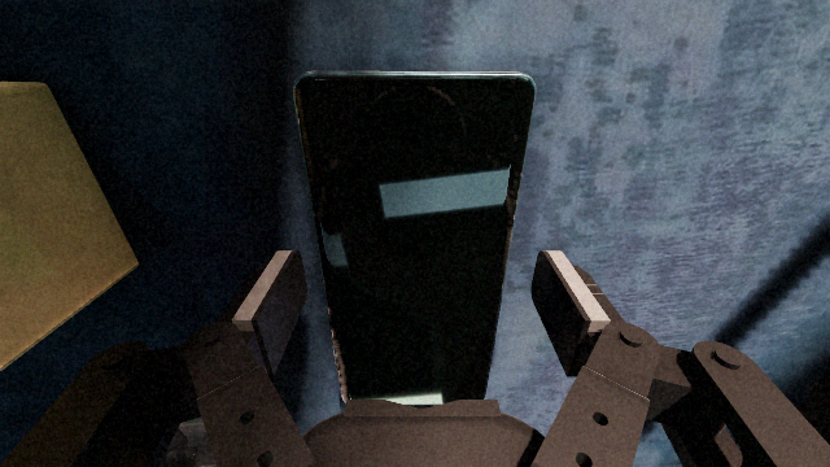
Lining up the fingers on the surface at x=305, y=182 means moving them 4.3cm to the left and 2.8cm up.
Counting only the direction the gripper points, the surface at x=320, y=366 is ahead of the jaw tips by 1.2cm.
To be in line with the surface at x=320, y=366, the fingertips should slide 5.1cm to the left.
